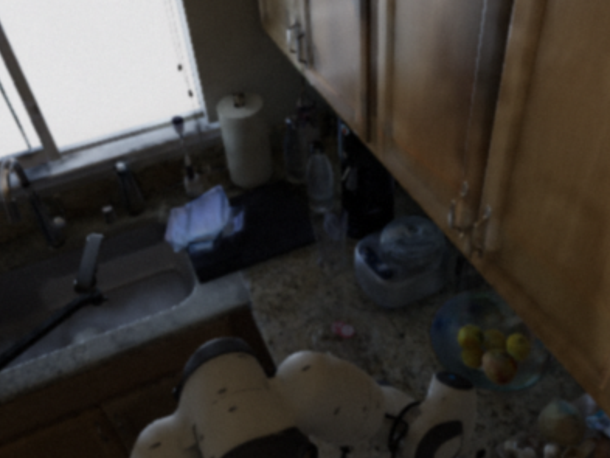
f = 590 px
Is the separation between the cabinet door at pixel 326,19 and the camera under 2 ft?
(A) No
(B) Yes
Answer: (A) No
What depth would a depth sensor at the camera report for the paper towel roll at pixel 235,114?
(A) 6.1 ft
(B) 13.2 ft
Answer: (A) 6.1 ft
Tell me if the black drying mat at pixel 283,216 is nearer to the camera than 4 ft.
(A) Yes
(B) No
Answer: (B) No
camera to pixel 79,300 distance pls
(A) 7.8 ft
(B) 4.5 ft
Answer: (B) 4.5 ft
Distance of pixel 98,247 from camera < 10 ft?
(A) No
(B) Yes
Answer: (B) Yes
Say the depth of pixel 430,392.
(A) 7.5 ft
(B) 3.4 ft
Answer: (B) 3.4 ft
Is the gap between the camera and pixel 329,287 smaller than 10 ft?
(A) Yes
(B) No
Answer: (A) Yes
